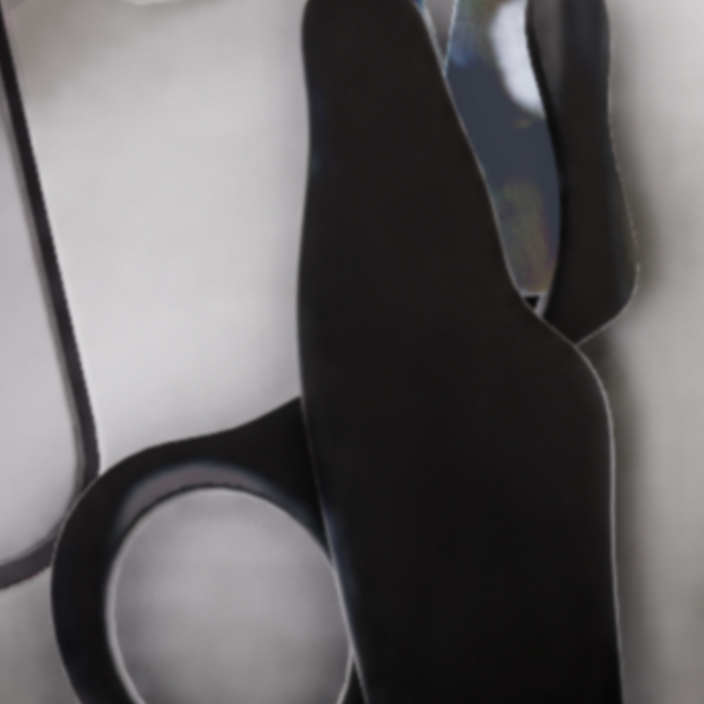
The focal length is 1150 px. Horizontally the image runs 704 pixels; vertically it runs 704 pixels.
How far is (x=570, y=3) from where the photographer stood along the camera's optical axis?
110 mm

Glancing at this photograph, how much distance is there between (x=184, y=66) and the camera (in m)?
0.118

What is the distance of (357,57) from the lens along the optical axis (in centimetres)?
10.6

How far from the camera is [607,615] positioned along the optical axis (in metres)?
0.100

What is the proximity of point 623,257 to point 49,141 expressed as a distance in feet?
0.191

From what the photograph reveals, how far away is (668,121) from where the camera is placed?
0.119 m

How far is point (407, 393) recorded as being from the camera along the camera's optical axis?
101 millimetres

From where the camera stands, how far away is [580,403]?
10.2 centimetres

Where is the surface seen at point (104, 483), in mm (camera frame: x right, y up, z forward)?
(-22, -11, 102)

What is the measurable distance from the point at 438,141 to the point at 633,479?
0.038 m

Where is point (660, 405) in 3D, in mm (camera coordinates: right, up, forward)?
(30, -5, 115)

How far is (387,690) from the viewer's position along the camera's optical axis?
3.85 inches

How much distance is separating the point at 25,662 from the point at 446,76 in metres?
0.068
